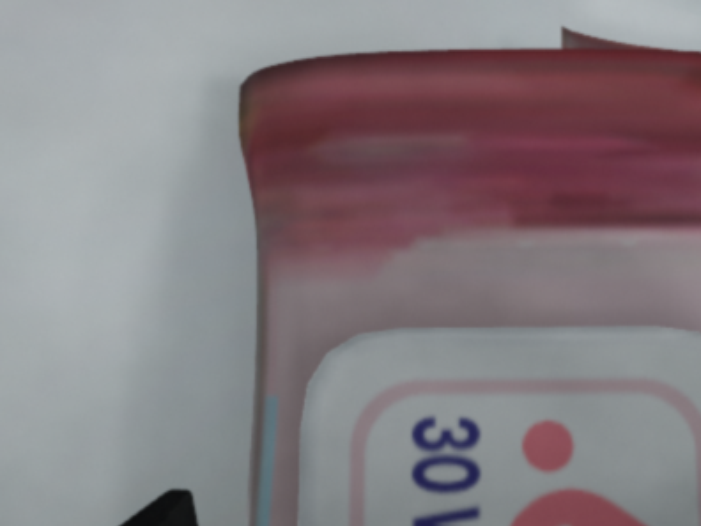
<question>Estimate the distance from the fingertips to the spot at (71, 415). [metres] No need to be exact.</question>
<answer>Distance is 0.08m.</answer>
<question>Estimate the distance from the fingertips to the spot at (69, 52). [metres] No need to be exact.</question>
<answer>Distance is 0.11m.</answer>
